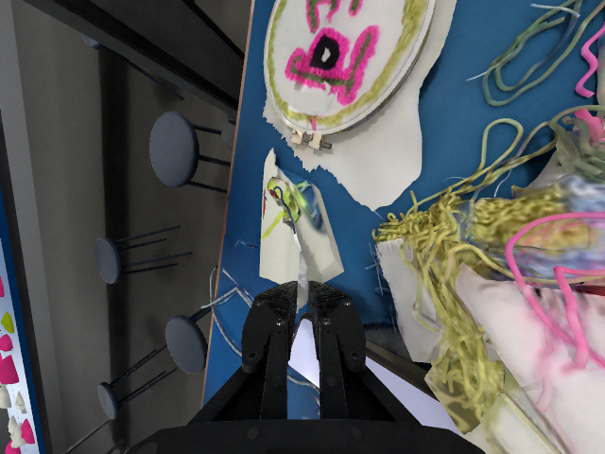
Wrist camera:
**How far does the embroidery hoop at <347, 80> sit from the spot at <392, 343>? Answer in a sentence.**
They're about 259 mm apart.

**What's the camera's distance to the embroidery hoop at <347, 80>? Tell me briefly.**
Looks like 157 mm.

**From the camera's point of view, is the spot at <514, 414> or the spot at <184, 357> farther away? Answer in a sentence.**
That's the spot at <184, 357>.

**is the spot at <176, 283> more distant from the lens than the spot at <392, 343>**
Yes.

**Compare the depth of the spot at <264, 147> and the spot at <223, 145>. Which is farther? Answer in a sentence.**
The spot at <223, 145> is more distant.

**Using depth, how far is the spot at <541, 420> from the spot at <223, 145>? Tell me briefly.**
Roughly 1440 mm in a straight line.

